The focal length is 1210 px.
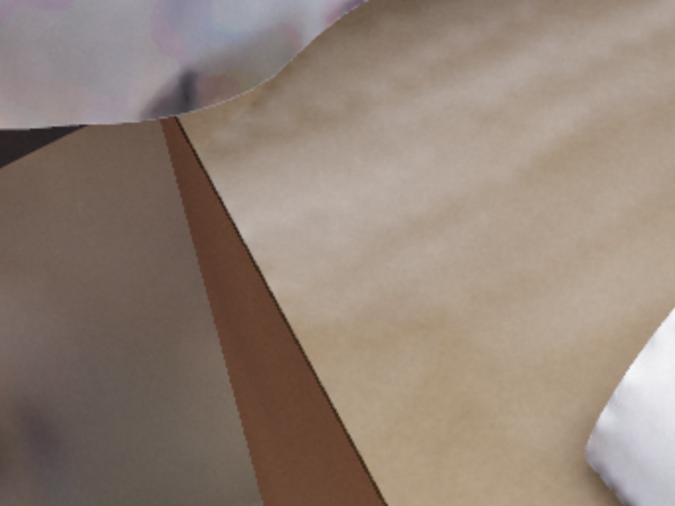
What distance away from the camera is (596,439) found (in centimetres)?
34.5

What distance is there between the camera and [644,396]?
0.327 m

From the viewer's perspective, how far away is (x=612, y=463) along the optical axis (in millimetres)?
340

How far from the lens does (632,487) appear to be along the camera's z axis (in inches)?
13.16

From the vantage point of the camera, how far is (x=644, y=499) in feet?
1.084
